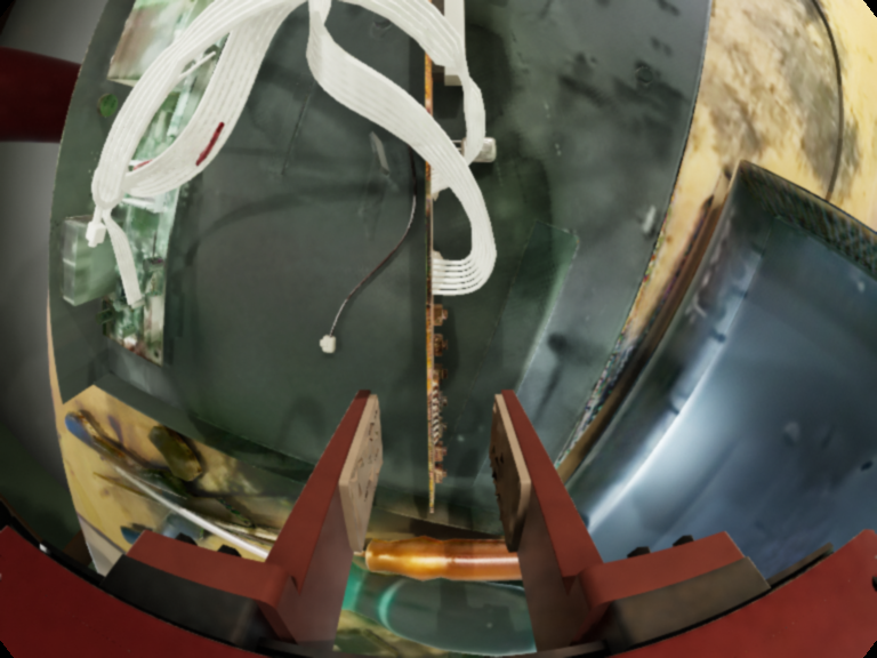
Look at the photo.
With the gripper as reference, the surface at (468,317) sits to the right.
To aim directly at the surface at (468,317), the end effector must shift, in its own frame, up.
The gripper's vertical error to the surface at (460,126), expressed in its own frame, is 3.5 inches up.
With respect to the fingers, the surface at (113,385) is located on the left.
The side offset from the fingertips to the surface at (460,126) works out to 0.3 inches to the right.
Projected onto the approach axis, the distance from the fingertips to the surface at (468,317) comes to 1.0 inches.
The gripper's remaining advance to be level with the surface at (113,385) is 0.9 inches.
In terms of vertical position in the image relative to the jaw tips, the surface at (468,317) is further up.
